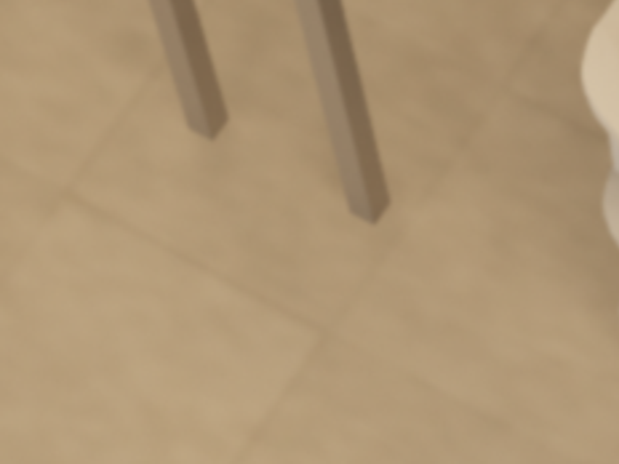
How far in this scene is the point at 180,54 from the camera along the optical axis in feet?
14.691

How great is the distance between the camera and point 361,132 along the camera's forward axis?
173.59 inches

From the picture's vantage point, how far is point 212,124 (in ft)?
15.073

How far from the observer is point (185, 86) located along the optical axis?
14.887ft

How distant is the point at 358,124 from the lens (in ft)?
14.418

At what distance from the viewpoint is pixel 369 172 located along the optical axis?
4.472 meters

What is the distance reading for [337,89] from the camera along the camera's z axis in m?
4.321
